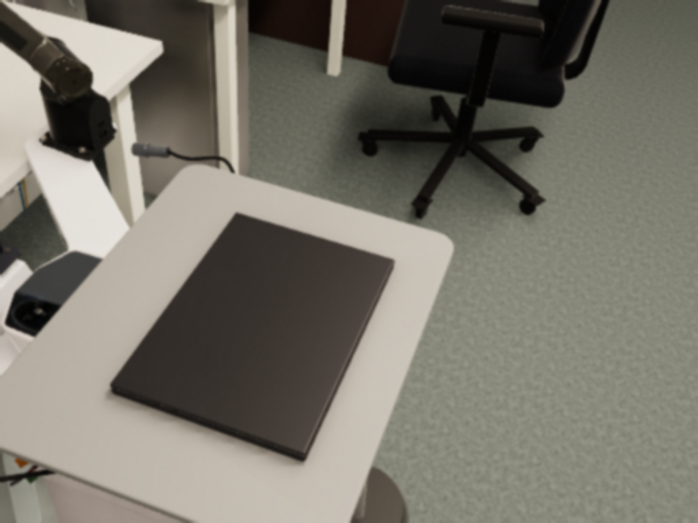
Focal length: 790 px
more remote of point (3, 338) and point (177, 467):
point (3, 338)
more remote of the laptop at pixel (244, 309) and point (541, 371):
point (541, 371)
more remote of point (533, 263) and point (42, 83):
point (533, 263)
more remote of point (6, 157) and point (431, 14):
point (431, 14)
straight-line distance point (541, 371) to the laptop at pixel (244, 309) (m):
1.24
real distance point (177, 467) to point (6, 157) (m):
0.70
